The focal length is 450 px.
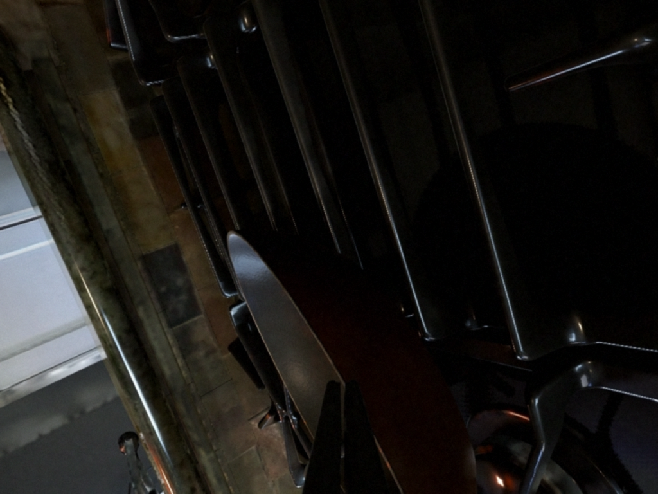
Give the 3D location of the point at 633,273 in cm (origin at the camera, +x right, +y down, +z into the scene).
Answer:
(12.3, 1.1, 18.0)

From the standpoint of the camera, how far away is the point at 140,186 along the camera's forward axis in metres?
0.55

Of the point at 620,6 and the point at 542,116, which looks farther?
the point at 542,116

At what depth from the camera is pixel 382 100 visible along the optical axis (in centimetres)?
25.5

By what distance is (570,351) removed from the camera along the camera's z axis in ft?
0.60

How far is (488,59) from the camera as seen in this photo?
0.644 feet

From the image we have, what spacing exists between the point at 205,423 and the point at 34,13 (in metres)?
0.52

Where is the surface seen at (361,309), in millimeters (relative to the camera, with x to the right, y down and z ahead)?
(12, 23, 162)

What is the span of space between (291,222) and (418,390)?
205mm

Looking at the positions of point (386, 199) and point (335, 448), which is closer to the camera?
point (335, 448)

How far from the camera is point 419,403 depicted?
0.15 meters

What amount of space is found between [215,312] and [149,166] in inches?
8.05

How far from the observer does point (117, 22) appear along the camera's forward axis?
430 mm

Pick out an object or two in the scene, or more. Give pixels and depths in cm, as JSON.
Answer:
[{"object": "stovetop", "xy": [610, 316], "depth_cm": 16.7}]

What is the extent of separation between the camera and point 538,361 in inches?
7.41

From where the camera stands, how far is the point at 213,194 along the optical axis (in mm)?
524

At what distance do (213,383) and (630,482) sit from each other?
1.592 feet

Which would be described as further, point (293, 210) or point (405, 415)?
point (293, 210)
